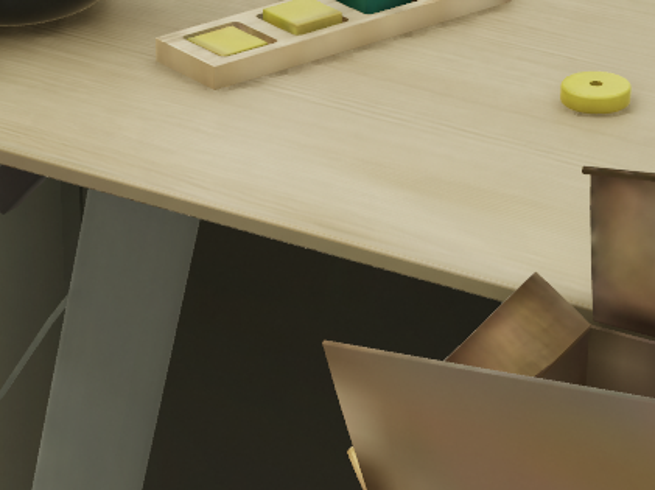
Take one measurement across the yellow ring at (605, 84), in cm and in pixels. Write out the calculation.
Real size ≈ 3.8 cm
Edges: (560, 92), (631, 92)
Size in the image = 631 − 560 = 71 px
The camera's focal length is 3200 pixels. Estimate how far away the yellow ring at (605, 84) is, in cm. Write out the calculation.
Distance = focal length × real size ÷ size in the image = 3200 × 3.8 ÷ 71 = 171.3 cm
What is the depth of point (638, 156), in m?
1.648
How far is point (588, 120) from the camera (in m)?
1.688
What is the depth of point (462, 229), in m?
1.573
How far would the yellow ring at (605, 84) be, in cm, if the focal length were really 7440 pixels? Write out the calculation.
Distance = focal length × real size ÷ size in the image = 7440 × 3.8 ÷ 71 = 398.2 cm
